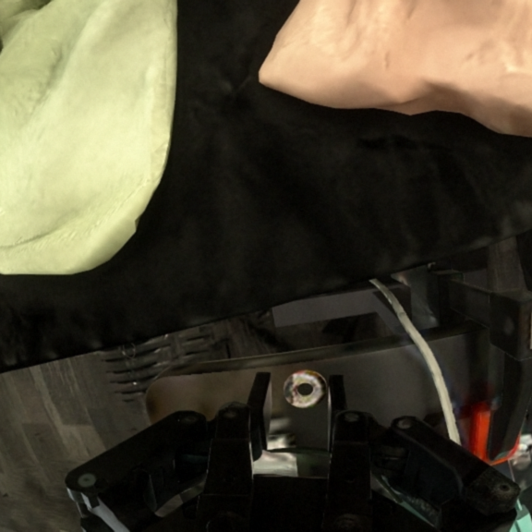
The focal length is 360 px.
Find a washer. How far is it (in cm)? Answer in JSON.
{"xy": [321, 386], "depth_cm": 17.2}
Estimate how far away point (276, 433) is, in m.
0.178
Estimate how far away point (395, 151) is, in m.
0.126
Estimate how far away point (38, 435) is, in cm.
109.1
